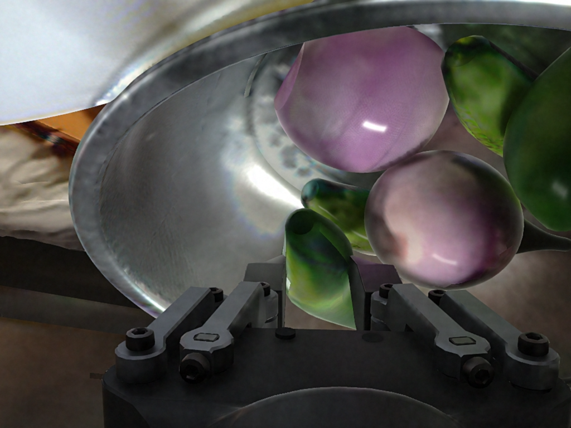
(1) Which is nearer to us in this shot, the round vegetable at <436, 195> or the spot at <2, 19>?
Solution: the spot at <2, 19>
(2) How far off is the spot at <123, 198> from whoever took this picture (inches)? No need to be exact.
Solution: 12 in
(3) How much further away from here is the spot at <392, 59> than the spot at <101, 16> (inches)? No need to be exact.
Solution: 4 in
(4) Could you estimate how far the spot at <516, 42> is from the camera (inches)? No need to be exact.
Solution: 11 in
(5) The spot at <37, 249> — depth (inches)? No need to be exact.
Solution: 19 in
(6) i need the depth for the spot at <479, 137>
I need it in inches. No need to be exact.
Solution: 11 in
